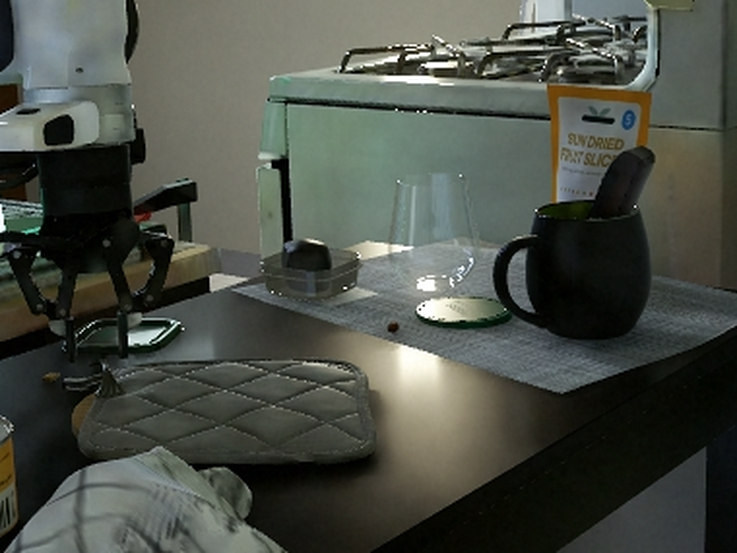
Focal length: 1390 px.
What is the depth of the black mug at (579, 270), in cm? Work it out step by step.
Physical span ≈ 13.2 cm
Edges: (493, 270), (651, 270)
Span in pixels = 651 - 493 = 158 px
Distance from the camera = focal length × physical span / span in pixels = 1390 × 13.2 / 158 = 116.1 cm
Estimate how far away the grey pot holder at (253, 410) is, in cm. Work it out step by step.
Physical span ≈ 20.7 cm
Edges: (89, 411), (369, 411)
Span in pixels = 369 - 89 = 280 px
Distance from the camera = focal length × physical span / span in pixels = 1390 × 20.7 / 280 = 102.8 cm
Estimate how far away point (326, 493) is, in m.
0.899
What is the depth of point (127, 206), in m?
1.138
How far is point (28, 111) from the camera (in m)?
1.088
